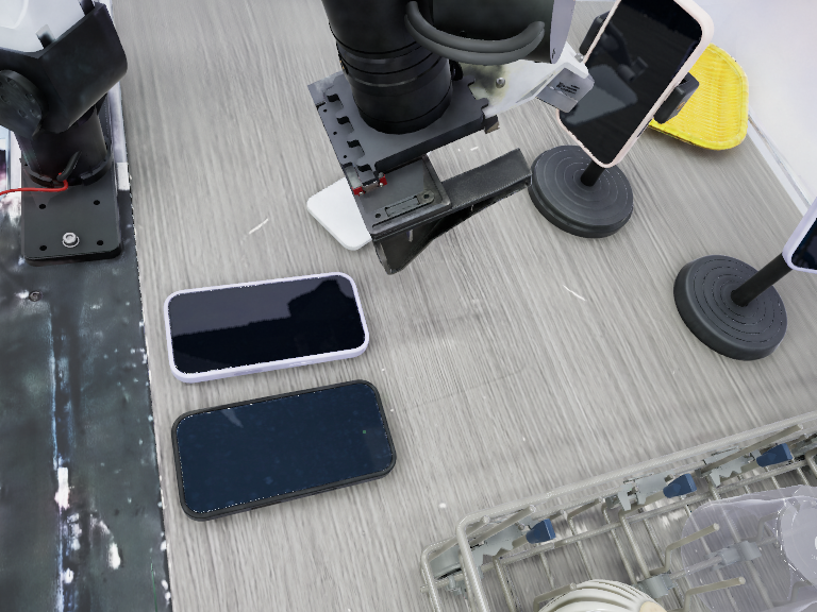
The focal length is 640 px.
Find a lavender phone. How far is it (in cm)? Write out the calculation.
Pixel: (212, 325)
Endpoints: (167, 338), (363, 314)
Apparent span = sqrt((363 - 167)^2 + (338 - 314)^2) = 197 px
Real span: about 15.1 cm
Depth = focal length * real span / apparent span = 640 * 15.1 / 197 = 49.1 cm
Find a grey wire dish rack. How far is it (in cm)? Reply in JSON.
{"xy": [446, 557], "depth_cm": 42.1}
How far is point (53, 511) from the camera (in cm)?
41.5
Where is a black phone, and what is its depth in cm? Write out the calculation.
Pixel: (353, 434)
Endpoints: (175, 471), (387, 421)
Apparent span = sqrt((387 - 175)^2 + (471 - 421)^2) = 218 px
Real span: about 15.1 cm
Depth = focal length * real span / apparent span = 640 * 15.1 / 218 = 44.3 cm
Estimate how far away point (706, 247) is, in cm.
67.0
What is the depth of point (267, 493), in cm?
43.7
